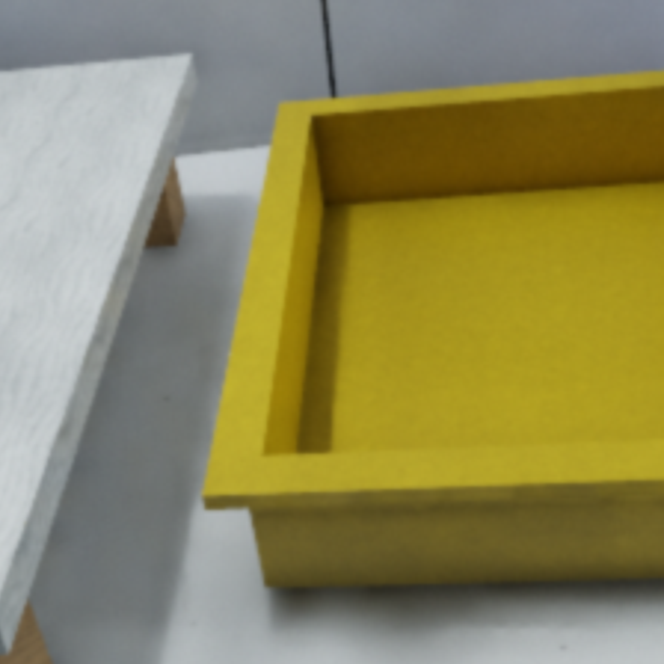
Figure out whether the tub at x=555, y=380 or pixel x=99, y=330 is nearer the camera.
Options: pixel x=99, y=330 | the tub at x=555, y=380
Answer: pixel x=99, y=330
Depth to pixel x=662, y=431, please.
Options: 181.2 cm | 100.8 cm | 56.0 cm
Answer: 56.0 cm
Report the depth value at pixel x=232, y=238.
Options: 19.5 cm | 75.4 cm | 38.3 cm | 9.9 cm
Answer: 75.4 cm
